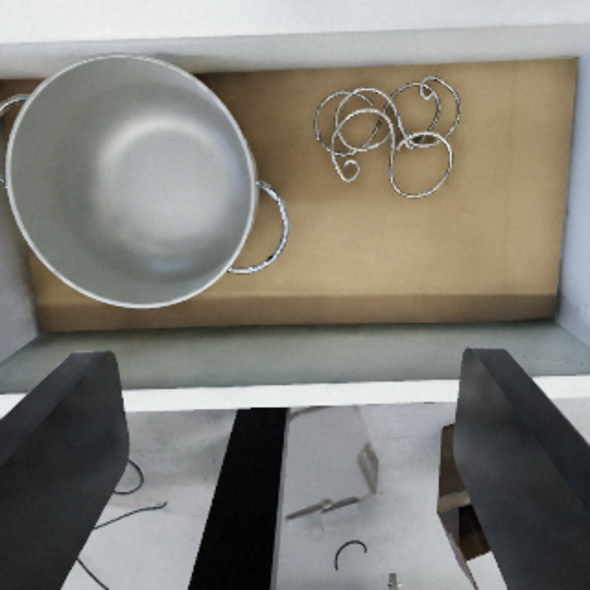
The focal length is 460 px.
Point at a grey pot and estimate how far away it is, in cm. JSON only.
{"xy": [161, 216], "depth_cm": 27.9}
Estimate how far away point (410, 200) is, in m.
0.272
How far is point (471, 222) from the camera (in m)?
0.273
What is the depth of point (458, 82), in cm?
25.6
